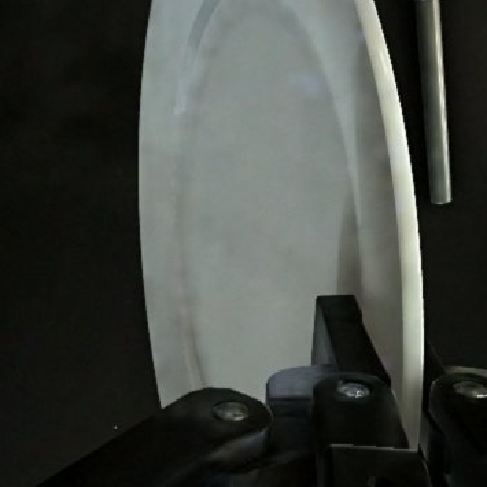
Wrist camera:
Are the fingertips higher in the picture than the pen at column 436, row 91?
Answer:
No.
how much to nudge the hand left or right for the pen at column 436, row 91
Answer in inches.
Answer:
2.6 inches right.
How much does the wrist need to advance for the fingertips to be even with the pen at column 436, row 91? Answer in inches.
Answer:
7.6 inches.
